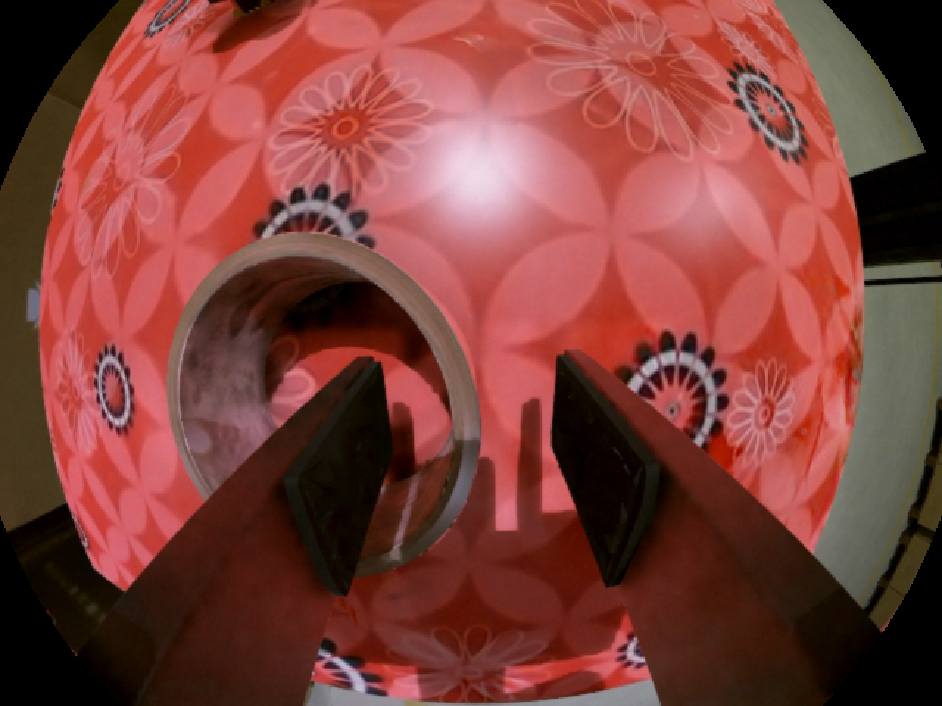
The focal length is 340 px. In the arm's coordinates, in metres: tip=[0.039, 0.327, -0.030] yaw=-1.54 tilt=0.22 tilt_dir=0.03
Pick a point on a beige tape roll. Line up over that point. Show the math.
Beige tape roll: pixel (220, 369)
Spot straight below the gripper: (470, 380)
Gap right in the picture: about -0.078 m
Gap up in the picture: about 0.008 m
Picture right, in the arm's axes = (cos(yaw), sin(yaw)) = (cos(-1.54), sin(-1.54)) = (0.031, -1.000)
Picture up, in the arm's axes = (-sin(yaw), cos(yaw)) = (1.000, 0.031)
Move = gap right * picture right + gap up * picture up = -0.078 * (0.031, -1.000) + 0.008 * (1.000, 0.031) = (0.006, 0.078) m
Target = tip + move = (0.039, 0.327) + (0.006, 0.078) = (0.045, 0.405) m
Length of the move = sqrt(0.006^2 + 0.078^2) = 0.078 m
Already lined up (within 0.02 m)? 0.078 >= 0.02, so no
